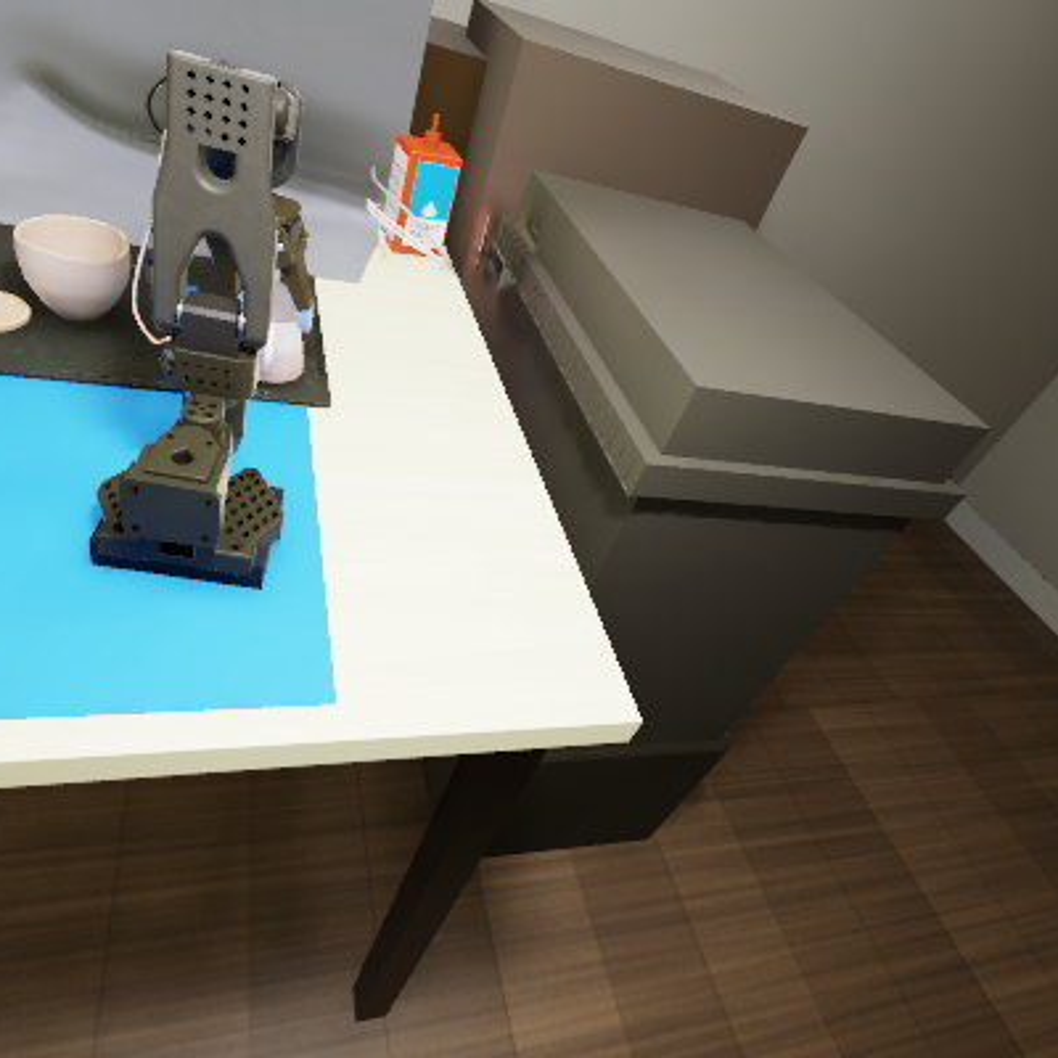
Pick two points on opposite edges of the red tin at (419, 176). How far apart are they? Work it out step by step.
Physical size ≈ 8.1 cm
Edge pixels: (391, 170), (456, 185)
Apparent size = √((456 − 391)² + (185 − 170)²) = 67 px
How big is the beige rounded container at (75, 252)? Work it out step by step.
Physical size ≈ 9.0 cm
Edge pixels: (71, 216), (71, 320)
Apparent size = 320 − 216 = 104 px
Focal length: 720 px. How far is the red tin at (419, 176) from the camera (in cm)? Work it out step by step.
Depth = focal length × physical size ÷ apparent size = 720 × 8.1 ÷ 67 = 87.0 cm
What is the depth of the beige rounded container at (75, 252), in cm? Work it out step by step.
Depth = focal length × physical size ÷ apparent size = 720 × 9.0 ÷ 104 = 62.3 cm
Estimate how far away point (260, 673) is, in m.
0.41
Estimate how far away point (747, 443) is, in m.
0.64
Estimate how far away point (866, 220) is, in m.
1.61
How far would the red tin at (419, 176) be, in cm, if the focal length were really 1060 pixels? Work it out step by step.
Depth = focal length × physical size ÷ apparent size = 1060 × 8.1 ÷ 67 = 128.1 cm
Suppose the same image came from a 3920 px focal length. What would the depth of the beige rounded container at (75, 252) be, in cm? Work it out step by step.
Depth = focal length × physical size ÷ apparent size = 3920 × 9.0 ÷ 104 = 339.2 cm
